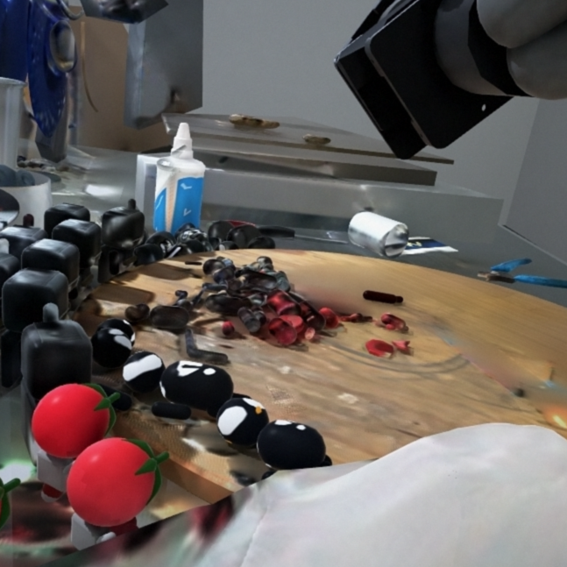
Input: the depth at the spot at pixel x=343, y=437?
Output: Its depth is about 10.6 inches.
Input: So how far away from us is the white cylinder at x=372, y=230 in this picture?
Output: 24.2 inches from the camera.
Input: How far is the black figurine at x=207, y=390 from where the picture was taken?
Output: Somewhere near 10.4 inches.
